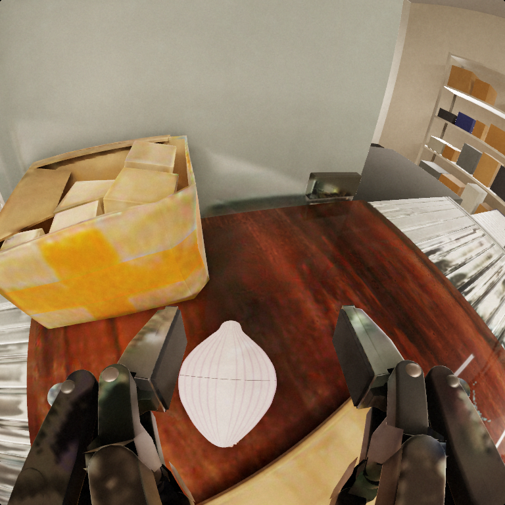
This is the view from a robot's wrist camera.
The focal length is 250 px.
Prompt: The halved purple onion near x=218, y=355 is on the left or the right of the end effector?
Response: Pretty sure it's left.

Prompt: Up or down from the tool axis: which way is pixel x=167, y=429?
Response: Shift down.

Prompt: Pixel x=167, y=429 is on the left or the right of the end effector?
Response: Pretty sure it's left.

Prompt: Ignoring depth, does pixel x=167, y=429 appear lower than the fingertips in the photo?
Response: Yes.

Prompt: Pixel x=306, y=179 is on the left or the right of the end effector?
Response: Pretty sure it's right.

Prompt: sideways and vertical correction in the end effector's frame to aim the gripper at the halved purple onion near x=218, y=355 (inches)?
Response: Go 1.2 in left and 3.3 in down.

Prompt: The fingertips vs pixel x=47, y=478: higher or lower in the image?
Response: In the image, the fingertips appear higher than pixel x=47, y=478.

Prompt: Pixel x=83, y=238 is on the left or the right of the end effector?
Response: Pretty sure it's left.

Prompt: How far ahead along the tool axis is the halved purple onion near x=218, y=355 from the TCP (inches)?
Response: Around 2.0 in to go.

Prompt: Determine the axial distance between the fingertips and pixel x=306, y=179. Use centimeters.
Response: Around 36.7 cm forward.

